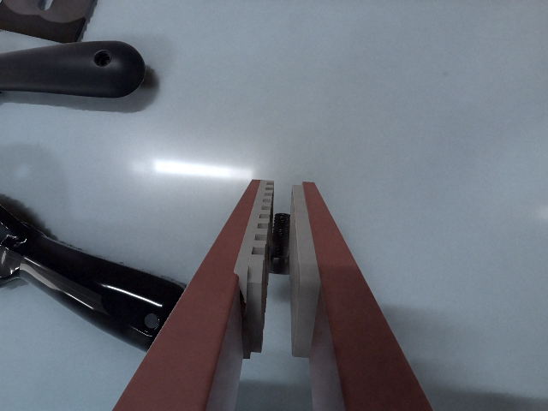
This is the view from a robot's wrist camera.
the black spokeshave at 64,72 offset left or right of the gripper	Left: 9.2 centimeters.
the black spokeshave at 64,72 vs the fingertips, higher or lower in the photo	Higher.
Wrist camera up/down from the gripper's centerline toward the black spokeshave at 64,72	Up.
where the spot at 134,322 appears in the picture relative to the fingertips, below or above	Below.
